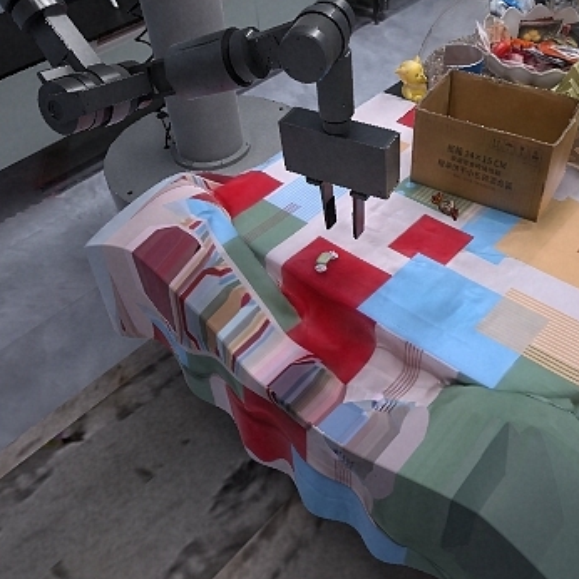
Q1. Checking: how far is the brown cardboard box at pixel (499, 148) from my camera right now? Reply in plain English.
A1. Estimated at 95.4 centimeters.

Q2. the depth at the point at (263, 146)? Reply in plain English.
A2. It's 146.6 centimeters away.

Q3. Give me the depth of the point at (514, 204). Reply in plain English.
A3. It's 101.1 centimeters away.

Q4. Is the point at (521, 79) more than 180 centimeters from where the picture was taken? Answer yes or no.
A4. No

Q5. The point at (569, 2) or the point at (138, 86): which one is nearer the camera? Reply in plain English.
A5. the point at (138, 86)

